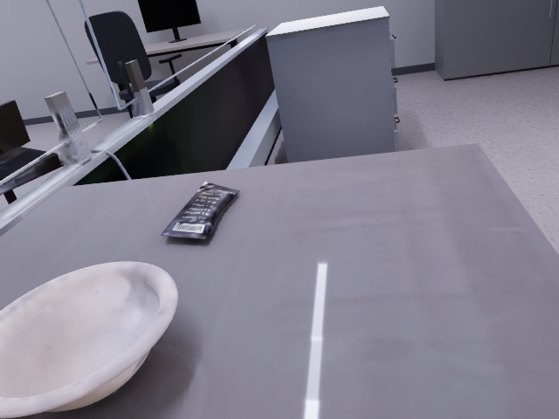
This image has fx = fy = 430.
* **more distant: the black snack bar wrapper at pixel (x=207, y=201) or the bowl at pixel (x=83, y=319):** the black snack bar wrapper
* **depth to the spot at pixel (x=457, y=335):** 30 cm
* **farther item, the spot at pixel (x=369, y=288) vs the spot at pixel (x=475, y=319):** the spot at pixel (x=369, y=288)
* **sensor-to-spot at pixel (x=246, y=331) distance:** 34 cm
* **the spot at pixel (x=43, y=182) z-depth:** 96 cm
